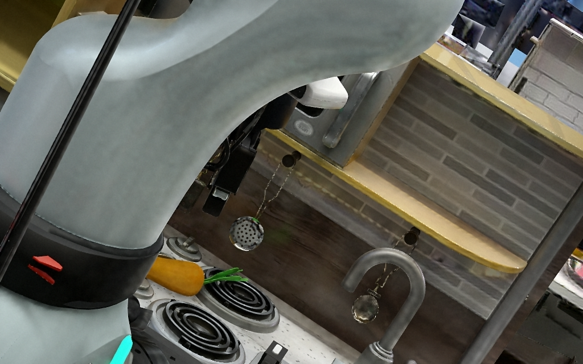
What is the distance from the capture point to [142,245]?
0.630 meters

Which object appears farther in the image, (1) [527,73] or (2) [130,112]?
(1) [527,73]

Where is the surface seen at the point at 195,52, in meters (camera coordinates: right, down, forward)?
(-0.047, -0.064, 0.566)

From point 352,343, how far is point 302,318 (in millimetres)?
79

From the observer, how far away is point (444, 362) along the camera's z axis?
1.591 m

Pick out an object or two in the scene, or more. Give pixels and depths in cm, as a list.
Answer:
- toy carrot [184,285]: 145.5 cm
- hob knob [192,249]: 158.8 cm
- hanging metal disc [366,311]: 155.2 cm
- tap spout [366,264]: 143.5 cm

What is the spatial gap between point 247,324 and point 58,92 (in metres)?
0.926

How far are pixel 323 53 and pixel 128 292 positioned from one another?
6.98 inches

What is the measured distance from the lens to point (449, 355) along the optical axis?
62.52 inches

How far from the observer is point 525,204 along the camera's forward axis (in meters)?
1.504

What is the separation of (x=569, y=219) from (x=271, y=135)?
40.9 centimetres

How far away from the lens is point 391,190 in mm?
1466

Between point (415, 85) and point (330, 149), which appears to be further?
point (415, 85)

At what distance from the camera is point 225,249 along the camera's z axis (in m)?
1.640

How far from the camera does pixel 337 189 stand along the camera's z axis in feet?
5.119

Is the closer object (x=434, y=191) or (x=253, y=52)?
(x=253, y=52)

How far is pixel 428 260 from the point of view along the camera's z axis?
1.548m

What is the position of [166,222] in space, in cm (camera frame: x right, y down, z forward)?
(-7.0, 2.2, 64.3)
